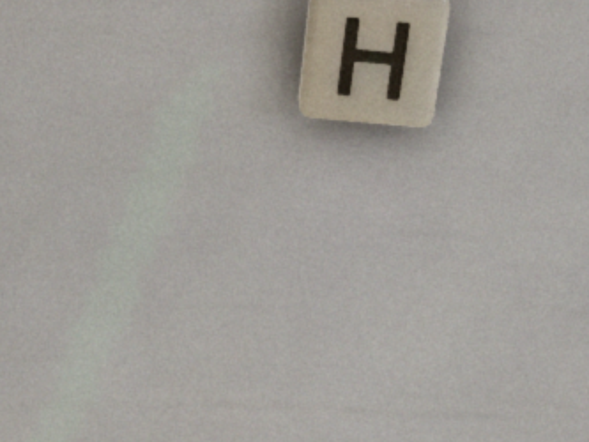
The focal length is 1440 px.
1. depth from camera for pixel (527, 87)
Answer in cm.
21.1 centimeters.
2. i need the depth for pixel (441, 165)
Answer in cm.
21.5 centimeters.
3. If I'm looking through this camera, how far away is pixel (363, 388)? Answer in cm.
23.0 centimeters.
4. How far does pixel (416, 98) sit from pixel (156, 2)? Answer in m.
0.039 meters.
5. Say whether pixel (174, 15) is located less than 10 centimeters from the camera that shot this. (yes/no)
No.
